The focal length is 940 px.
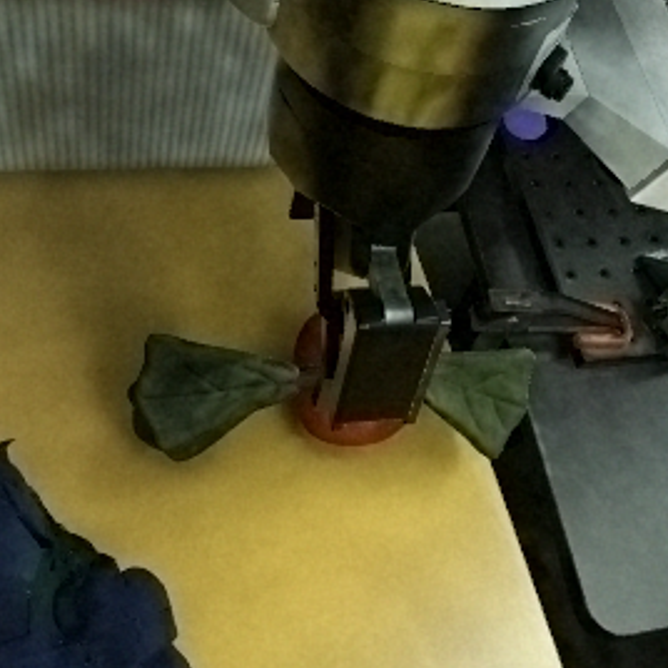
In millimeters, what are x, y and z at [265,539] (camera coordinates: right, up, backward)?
(-34, -106, -522)

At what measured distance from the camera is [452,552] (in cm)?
53.6

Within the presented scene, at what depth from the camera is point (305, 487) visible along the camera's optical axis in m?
0.54

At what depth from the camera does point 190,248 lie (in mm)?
604

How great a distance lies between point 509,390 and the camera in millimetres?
511

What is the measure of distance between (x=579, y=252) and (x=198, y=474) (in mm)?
286

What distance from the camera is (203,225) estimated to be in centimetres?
61.4

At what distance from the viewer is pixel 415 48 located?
0.742ft

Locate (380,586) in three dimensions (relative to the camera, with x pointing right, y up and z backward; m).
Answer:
(0.026, -0.131, -0.520)

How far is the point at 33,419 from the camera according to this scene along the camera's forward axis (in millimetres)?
533

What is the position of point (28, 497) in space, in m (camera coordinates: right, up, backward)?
(-0.138, -0.072, -0.461)

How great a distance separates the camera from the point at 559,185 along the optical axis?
2.142ft

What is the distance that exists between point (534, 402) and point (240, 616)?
0.682ft

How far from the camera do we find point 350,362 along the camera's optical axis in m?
0.31

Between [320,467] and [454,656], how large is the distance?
12.1cm
